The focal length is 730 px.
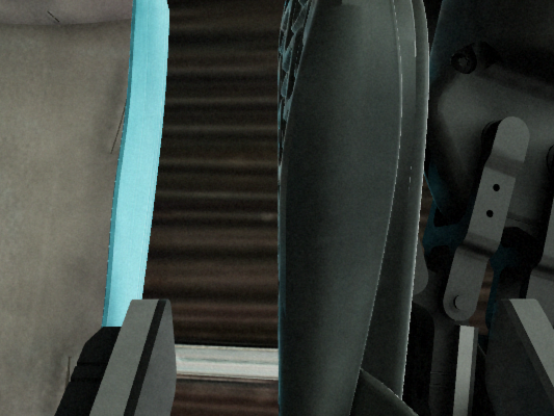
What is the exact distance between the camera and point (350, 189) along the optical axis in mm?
158

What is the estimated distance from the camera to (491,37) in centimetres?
23.6

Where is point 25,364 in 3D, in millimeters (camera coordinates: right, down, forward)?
(-129, 80, 376)

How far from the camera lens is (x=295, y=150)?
0.155m

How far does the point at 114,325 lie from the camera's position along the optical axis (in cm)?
30.8

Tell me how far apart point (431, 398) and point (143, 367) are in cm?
14.3

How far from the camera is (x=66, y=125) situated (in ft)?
1.368

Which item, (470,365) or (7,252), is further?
(7,252)

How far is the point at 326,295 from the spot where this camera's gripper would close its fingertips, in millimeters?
29

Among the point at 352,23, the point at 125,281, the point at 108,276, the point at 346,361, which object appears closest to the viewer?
the point at 352,23

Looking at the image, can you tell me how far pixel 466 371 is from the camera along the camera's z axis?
23.6cm

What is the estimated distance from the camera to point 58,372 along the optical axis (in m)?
0.374

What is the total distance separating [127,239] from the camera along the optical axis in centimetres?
33.0

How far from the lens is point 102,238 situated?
39.1cm

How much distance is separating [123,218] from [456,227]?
5.81 inches

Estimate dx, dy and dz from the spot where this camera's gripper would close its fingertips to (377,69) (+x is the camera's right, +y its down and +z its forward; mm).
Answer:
(10, -55, 11)

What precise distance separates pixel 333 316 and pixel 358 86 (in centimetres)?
5.6

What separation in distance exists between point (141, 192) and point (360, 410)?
0.657 feet

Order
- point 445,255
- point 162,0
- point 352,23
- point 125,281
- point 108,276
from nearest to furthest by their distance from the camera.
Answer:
point 352,23, point 445,255, point 108,276, point 125,281, point 162,0

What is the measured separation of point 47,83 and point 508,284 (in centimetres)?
29.2

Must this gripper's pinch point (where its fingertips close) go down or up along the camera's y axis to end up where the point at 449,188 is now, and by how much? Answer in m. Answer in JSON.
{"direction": "up", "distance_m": 0.032}

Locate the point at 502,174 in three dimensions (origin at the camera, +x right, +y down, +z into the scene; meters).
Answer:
(0.074, -0.011, 0.238)

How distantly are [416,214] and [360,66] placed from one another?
1.51 inches

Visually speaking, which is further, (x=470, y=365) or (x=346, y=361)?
(x=470, y=365)

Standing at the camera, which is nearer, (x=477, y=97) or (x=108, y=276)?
(x=477, y=97)

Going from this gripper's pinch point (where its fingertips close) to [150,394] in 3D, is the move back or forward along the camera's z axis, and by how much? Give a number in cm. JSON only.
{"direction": "back", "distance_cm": 2.1}

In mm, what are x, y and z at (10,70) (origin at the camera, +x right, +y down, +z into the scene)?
(-157, -81, 434)
